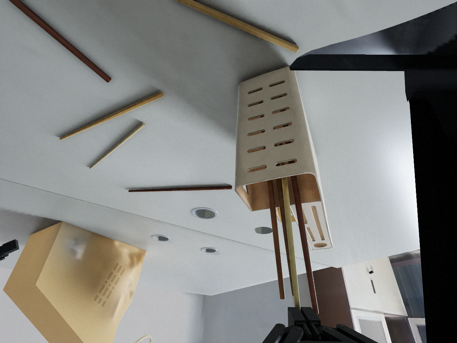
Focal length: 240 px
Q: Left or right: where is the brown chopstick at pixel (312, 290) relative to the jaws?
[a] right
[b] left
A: [a] right
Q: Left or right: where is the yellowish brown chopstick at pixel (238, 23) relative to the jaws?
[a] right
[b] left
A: [b] left
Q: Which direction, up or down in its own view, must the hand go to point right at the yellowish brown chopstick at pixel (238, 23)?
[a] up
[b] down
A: [a] up
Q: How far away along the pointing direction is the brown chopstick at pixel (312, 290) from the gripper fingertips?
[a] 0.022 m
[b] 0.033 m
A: [a] 0.022 m
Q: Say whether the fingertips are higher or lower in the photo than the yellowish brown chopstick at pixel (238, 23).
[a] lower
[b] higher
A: [a] lower
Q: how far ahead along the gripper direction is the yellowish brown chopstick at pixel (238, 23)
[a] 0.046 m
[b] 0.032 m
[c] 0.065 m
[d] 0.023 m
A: [a] 0.046 m
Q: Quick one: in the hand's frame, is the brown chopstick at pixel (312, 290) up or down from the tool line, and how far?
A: 0.011 m up
